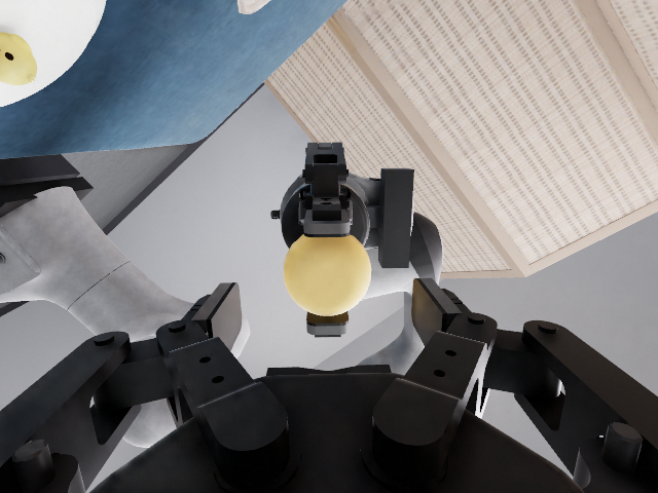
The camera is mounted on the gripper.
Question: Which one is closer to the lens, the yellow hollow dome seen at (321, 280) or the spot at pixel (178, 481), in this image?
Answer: the spot at pixel (178, 481)

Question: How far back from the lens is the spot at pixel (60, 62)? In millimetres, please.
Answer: ~304 mm

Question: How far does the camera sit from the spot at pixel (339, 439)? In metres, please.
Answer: ~0.065 m

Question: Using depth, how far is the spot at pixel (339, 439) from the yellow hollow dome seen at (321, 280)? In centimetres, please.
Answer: ~10.3 cm

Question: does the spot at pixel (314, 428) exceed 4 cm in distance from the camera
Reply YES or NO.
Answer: YES

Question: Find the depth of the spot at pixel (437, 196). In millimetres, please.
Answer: ~1187 mm

